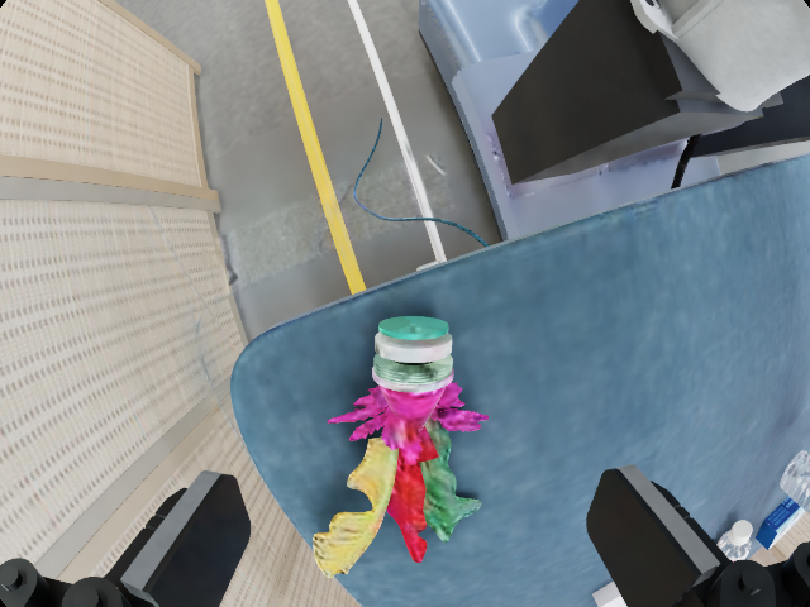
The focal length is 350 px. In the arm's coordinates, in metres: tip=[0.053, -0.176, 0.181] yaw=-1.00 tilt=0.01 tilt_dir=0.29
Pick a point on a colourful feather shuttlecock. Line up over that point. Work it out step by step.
Colourful feather shuttlecock: pixel (390, 474)
Where the gripper would land: (412, 360)
Offset right in the picture: about -0.013 m
Offset up in the picture: about -0.070 m
Picture right, in the arm's axes = (cos(yaw), sin(yaw)) = (cos(-1.00), sin(-1.00)) = (0.540, -0.841)
Picture up, in the arm's axes = (-sin(yaw), cos(yaw)) = (0.841, 0.540)
Move = offset right * picture right + offset up * picture up = -0.013 * (0.540, -0.841) + (-0.070) * (0.841, 0.540) = (-0.066, -0.027) m
Goal = tip + move = (0.053, -0.176) + (-0.066, -0.027) = (-0.013, -0.203) m
Distance to move = sqrt((-0.066)^2 + (-0.027)^2) = 0.071 m
Lined up before the move (within 0.02 m)? 0.071 >= 0.02, so no
